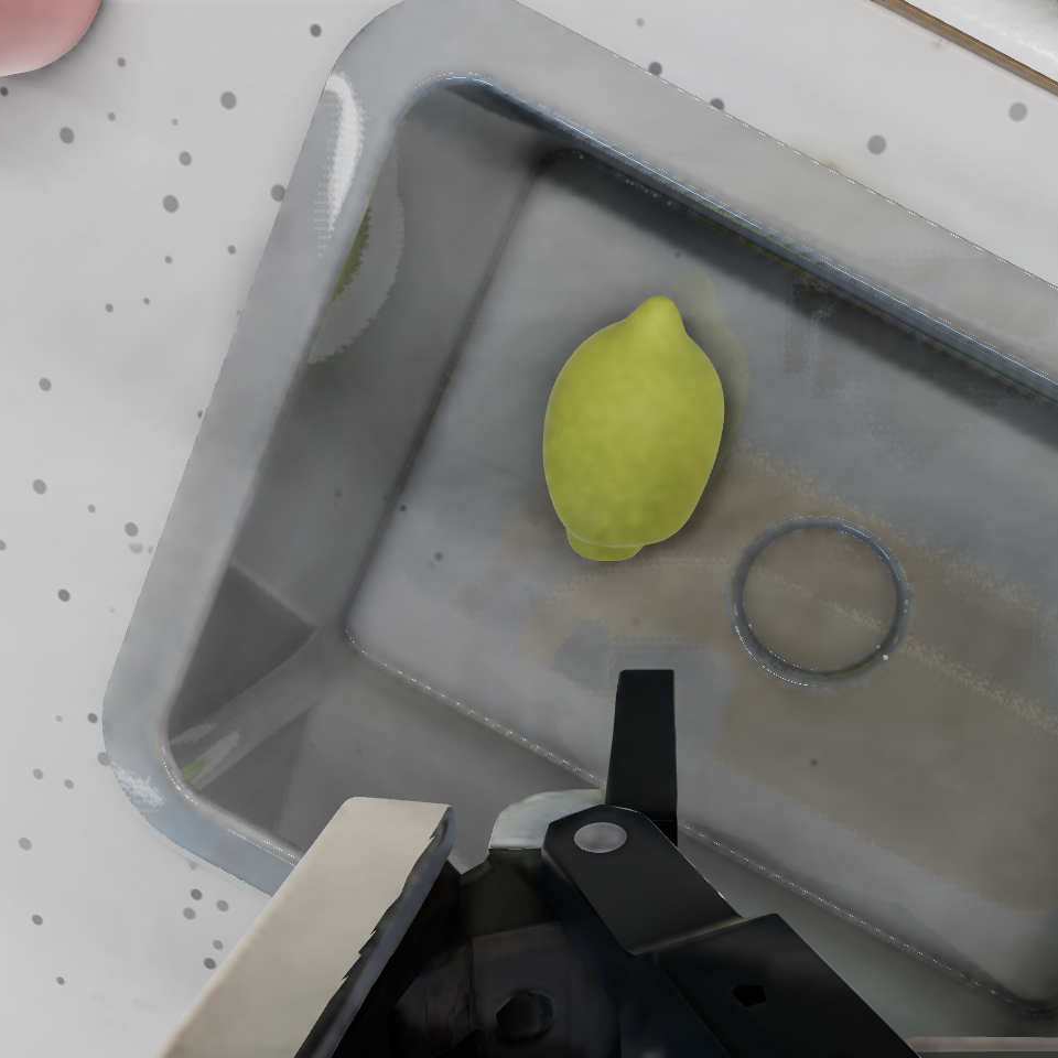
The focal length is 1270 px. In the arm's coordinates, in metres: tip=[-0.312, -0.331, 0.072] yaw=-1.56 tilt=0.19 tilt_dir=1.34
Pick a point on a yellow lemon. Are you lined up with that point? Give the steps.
Yellow lemon: at (630, 436)
Spot straight below the gripper: (916, 470)
Error right in the image: about -0.058 m
Error up in the image: about 0.015 m
Image right, in the arm's axes = (cos(yaw), sin(yaw)) = (cos(-1.56), sin(-1.56)) = (0.011, -1.000)
Image up, in the arm's axes = (-sin(yaw), cos(yaw)) = (1.000, 0.011)
Move = error right * image right + error up * image up = -0.058 * (0.011, -1.000) + 0.015 * (1.000, 0.011) = (0.014, 0.058) m
New position = tip + move = (-0.312, -0.331) + (0.014, 0.058) = (-0.298, -0.273) m
Distance to move = sqrt(0.014^2 + 0.058^2) = 0.060 m
Lined up (within 0.02 m)? 0.060 >= 0.02, so no
